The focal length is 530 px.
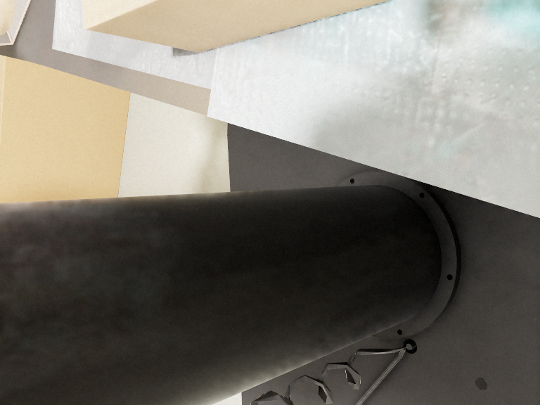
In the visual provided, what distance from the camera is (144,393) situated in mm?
306

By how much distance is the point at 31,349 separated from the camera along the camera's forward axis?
255 mm

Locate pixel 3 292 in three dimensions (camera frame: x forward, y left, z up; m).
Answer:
(0.255, 0.129, -0.044)

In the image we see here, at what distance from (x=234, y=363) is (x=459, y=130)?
0.218 metres

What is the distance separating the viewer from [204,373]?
0.340 meters

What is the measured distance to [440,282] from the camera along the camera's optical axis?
58.2 cm

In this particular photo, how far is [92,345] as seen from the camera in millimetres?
278

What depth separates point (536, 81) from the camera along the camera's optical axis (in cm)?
21.4

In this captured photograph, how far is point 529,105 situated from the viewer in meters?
0.217

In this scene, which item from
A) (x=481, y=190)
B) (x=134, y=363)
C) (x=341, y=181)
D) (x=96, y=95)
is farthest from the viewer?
(x=96, y=95)

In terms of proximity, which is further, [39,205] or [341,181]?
[341,181]

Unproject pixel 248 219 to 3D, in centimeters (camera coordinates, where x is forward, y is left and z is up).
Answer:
(40.3, 1.6, -1.3)

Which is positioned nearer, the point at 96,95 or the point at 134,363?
the point at 134,363

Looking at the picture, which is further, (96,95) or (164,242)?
(96,95)

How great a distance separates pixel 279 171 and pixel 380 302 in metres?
0.307

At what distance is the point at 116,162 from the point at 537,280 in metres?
1.492

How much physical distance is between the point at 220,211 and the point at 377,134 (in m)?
0.163

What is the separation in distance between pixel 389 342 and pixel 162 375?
1.304 feet

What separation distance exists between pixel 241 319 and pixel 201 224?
0.071 meters

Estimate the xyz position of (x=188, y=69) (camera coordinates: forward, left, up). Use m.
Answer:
(0.367, 0.057, 0.092)

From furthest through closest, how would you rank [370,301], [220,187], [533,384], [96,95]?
[96,95], [220,187], [533,384], [370,301]

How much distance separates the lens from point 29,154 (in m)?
1.558

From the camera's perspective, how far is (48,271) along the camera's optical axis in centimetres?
27.5
